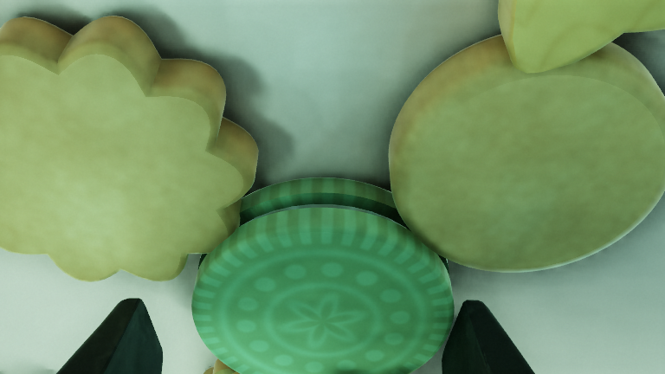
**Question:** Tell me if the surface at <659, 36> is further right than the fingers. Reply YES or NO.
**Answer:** YES.

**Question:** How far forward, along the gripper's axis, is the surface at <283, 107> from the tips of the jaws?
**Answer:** Approx. 1.1 cm.

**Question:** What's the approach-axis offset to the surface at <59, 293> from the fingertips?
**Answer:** Approx. 1.1 cm.

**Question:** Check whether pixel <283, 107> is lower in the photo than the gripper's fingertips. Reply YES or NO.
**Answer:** NO.

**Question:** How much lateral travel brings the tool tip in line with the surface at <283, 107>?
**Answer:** Left: 0.1 cm.

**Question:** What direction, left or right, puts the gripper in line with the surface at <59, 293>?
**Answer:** Left.

